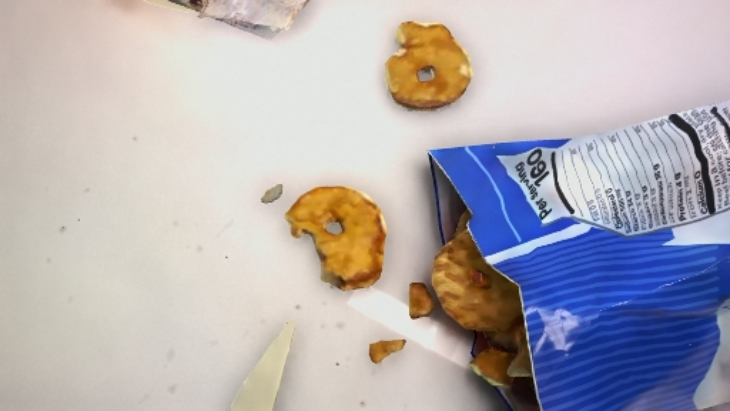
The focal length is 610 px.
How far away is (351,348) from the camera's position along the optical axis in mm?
225

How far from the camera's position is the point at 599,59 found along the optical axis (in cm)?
26.9

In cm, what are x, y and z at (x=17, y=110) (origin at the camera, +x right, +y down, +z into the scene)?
(-14.3, -3.9, 25.1)

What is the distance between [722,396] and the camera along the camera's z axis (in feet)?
0.709

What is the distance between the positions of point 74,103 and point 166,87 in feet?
0.123

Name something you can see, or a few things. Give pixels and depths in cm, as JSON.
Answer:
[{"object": "beige plastic knife", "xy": [273, 364], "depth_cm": 21.9}, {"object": "loose snack", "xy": [351, 257], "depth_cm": 23.1}]

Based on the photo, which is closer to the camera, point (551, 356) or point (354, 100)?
point (551, 356)

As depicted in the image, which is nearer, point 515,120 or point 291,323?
point 291,323

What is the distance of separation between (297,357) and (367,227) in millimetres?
55

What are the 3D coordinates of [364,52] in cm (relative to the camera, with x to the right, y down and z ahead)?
(0.0, -6.7, 26.6)

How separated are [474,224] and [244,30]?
0.136 m

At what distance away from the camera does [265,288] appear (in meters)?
0.231

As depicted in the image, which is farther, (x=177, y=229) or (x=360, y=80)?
(x=360, y=80)

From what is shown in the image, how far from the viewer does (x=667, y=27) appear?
27.5 centimetres

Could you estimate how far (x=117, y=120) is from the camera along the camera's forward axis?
25.1 cm

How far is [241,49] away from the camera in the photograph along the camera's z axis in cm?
26.4

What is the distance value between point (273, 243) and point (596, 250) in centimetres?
11.7

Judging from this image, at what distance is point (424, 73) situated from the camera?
26.3 cm
